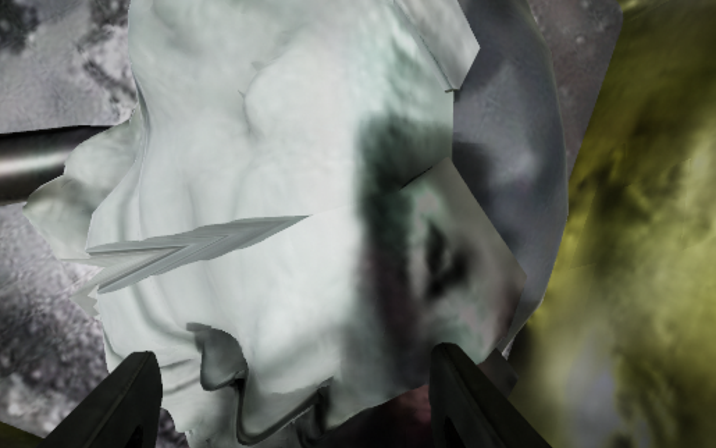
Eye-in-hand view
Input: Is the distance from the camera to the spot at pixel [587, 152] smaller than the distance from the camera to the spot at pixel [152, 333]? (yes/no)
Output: No.
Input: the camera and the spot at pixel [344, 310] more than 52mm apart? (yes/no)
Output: Yes.
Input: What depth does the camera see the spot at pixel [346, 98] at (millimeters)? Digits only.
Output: 113
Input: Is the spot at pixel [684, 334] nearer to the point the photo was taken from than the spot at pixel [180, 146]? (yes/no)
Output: No.
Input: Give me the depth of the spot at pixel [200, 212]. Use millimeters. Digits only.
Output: 105
